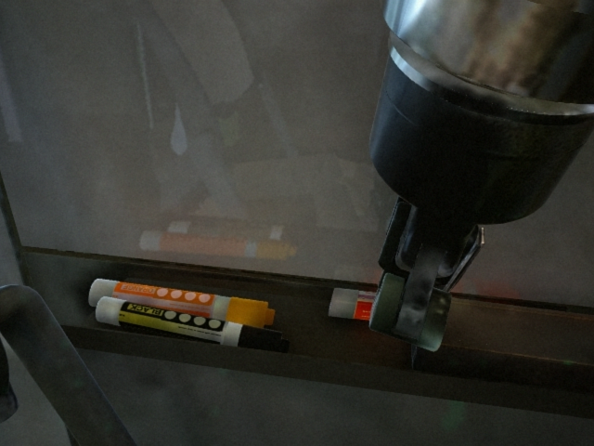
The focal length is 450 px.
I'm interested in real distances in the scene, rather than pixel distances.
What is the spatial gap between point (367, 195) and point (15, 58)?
0.762ft

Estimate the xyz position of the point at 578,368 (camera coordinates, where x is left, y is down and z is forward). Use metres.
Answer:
(-0.141, 0.072, 0.221)

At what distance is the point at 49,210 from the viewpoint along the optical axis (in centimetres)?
32.1

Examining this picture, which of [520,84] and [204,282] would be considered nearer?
[520,84]

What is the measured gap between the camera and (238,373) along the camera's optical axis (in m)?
0.36

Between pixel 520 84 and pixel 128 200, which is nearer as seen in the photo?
pixel 520 84

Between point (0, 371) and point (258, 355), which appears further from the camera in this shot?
point (258, 355)

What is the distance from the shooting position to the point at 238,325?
0.847 feet

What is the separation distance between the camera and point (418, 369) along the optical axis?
24.1 cm

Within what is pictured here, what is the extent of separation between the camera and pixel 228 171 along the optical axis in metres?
0.28

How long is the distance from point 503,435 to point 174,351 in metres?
0.27

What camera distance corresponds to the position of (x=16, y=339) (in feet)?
0.65

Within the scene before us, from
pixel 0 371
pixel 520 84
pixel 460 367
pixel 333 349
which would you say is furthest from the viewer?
pixel 333 349

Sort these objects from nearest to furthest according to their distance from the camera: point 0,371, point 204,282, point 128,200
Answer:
point 0,371 → point 128,200 → point 204,282

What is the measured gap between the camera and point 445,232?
16.3 cm

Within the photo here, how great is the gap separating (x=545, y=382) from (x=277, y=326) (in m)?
0.15

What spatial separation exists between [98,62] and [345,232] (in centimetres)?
18.4

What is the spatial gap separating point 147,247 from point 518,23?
0.28m

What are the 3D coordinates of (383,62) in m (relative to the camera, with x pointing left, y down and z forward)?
(-0.047, -0.087, 0.242)

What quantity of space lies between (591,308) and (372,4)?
239mm

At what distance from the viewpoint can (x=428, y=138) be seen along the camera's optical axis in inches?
5.64

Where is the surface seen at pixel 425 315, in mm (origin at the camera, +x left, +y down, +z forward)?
(-51, 36, 175)

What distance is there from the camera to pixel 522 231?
27.3 cm
